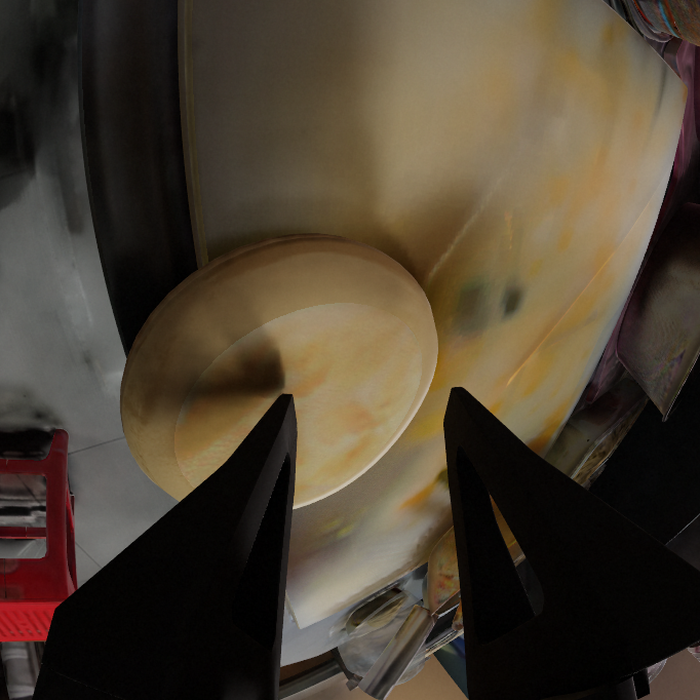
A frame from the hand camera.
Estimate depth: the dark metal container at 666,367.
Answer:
Roughly 30.4 cm
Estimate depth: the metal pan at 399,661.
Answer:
Roughly 33.0 cm
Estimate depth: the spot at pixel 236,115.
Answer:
Roughly 8.1 cm
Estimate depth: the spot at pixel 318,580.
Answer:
Roughly 28.6 cm
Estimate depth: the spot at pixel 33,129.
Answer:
Roughly 50.5 cm
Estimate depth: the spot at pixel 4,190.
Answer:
Roughly 53.2 cm
